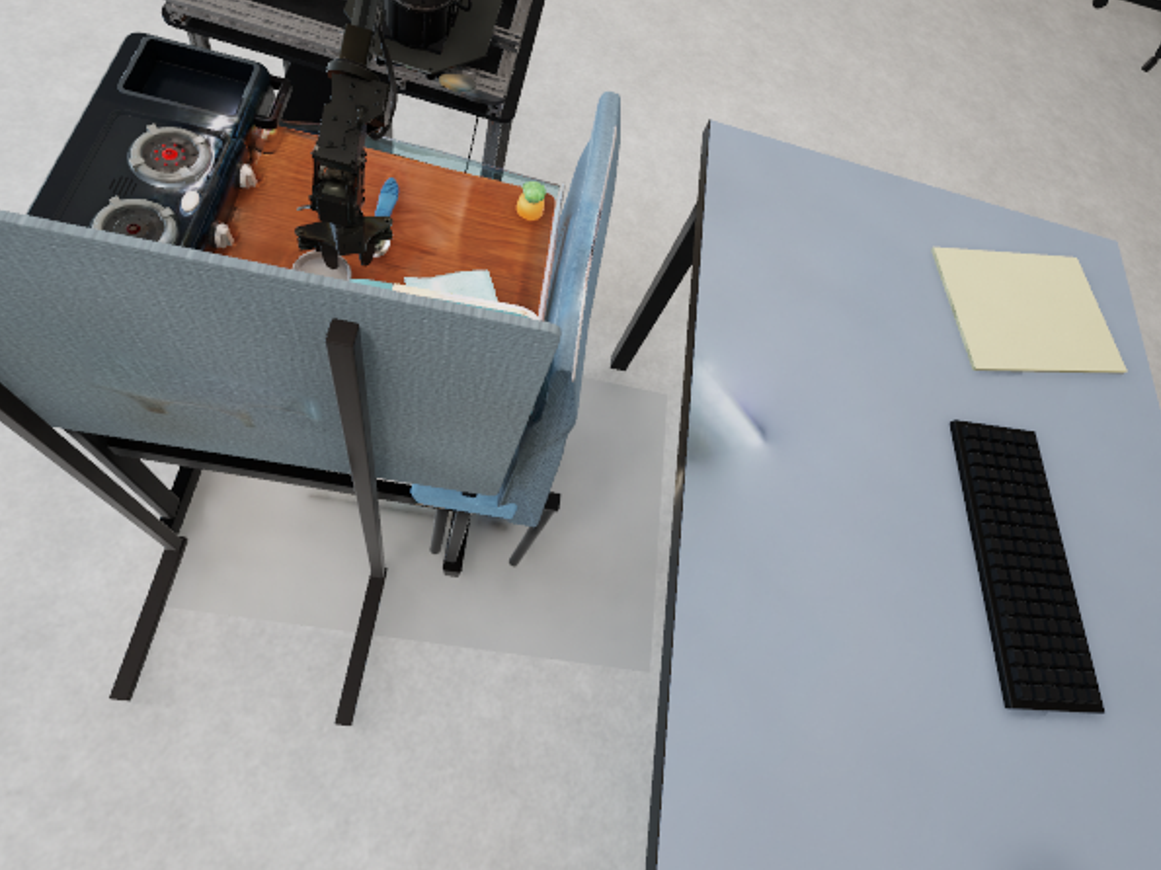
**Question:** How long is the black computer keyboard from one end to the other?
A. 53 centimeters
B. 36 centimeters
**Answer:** B. 36 centimeters

